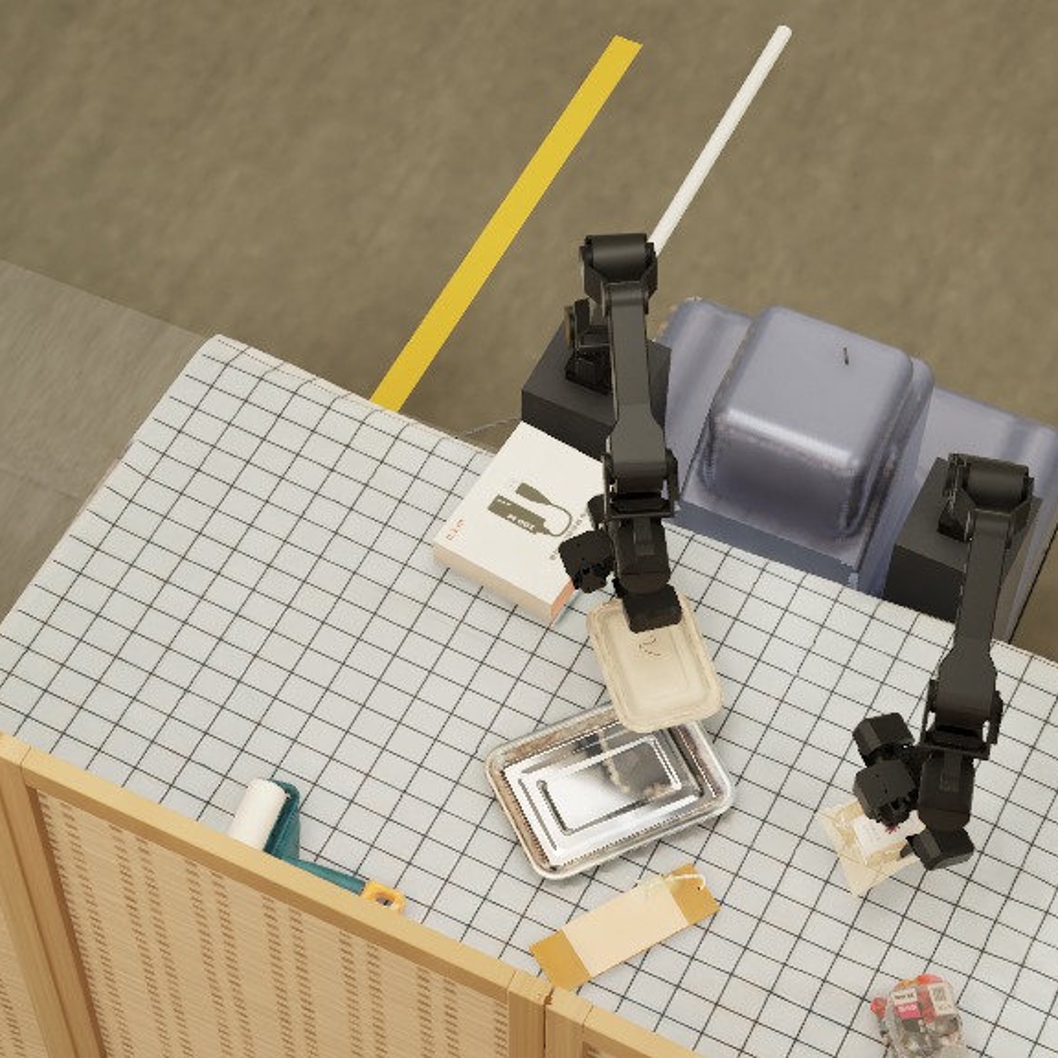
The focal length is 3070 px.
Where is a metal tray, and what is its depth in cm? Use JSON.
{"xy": [544, 777], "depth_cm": 350.7}
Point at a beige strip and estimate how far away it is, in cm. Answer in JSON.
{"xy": [662, 902], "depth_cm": 342.9}
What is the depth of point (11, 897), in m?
2.65
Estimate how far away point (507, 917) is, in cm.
341.6
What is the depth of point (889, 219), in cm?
490.2
